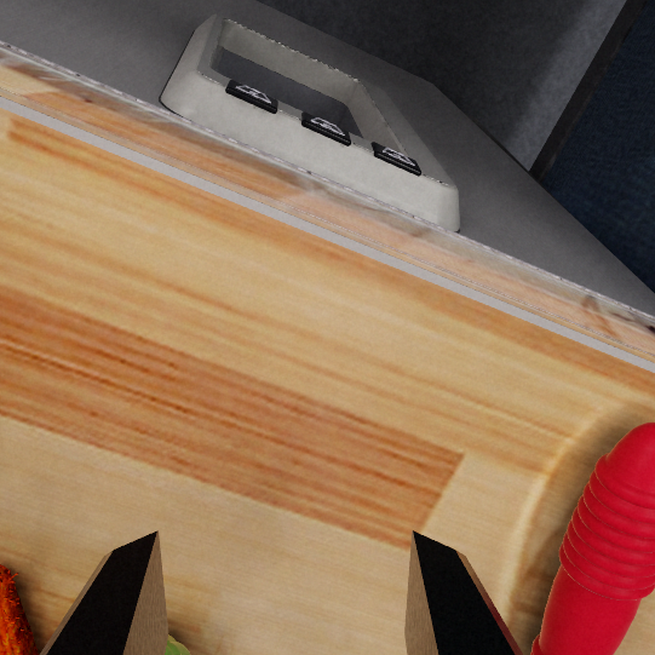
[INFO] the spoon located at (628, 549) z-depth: 18 centimeters
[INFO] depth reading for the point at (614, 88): 67 centimeters
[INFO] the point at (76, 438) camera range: 19 centimeters
